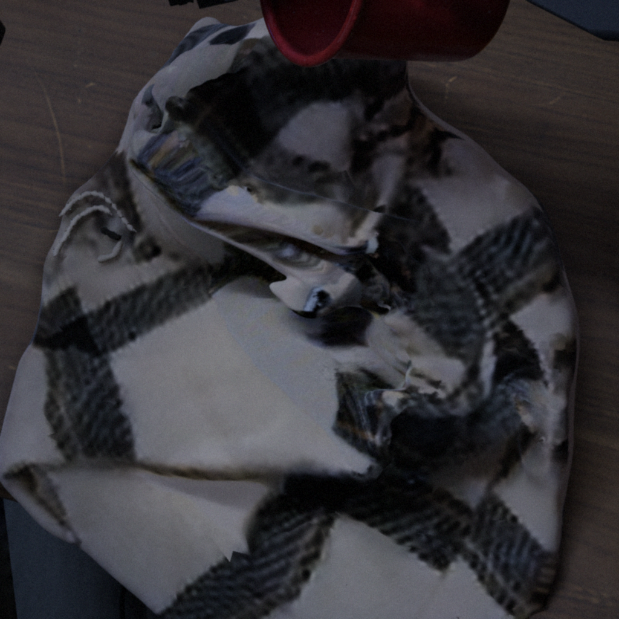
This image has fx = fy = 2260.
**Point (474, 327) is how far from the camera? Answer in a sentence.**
The camera is separated from point (474, 327) by 108cm.

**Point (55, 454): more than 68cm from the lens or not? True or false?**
true

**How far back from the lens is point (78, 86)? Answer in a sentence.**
From where the picture was taken, point (78, 86) is about 126cm away.

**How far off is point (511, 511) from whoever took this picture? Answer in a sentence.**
The camera sees point (511, 511) at a depth of 111cm.

